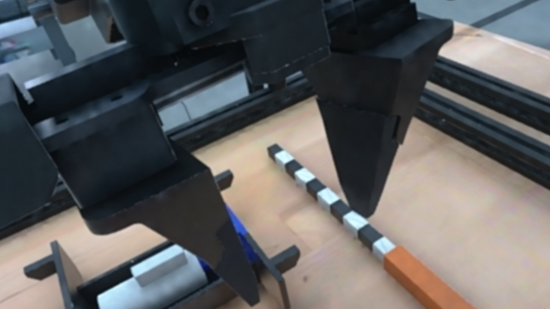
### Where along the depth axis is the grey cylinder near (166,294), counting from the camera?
24 centimeters

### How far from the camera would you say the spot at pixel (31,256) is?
31 centimeters

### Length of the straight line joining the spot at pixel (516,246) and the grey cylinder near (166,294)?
21 centimeters

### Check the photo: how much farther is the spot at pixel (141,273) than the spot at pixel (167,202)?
14 centimeters

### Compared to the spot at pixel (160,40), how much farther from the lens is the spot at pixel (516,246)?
15 centimeters

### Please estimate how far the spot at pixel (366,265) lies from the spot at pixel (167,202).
19 centimeters

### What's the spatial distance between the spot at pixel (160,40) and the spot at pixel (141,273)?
17 centimeters

